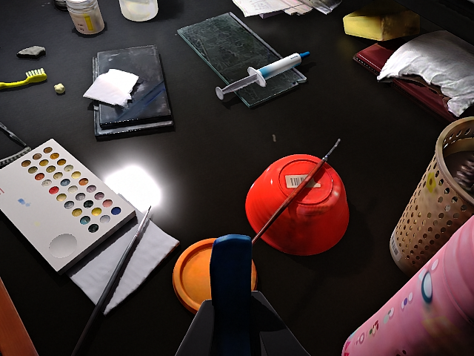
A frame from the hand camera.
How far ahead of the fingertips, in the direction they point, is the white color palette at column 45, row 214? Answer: Something like 0.276 meters.
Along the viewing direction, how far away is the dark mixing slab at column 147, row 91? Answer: It's roughly 0.516 meters from the lens.
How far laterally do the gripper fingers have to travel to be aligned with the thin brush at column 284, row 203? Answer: Roughly 0.059 meters right.
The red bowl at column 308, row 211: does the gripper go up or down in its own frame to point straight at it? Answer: Move the gripper down.
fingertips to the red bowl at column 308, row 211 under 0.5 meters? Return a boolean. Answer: True
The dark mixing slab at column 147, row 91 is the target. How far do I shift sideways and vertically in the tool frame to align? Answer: It's 0.092 meters left and 0.041 meters down.
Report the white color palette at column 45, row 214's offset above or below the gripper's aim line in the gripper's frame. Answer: It's 0.128 meters down in the gripper's frame.
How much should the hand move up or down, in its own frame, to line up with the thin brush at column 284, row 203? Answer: It's 0.100 meters down.
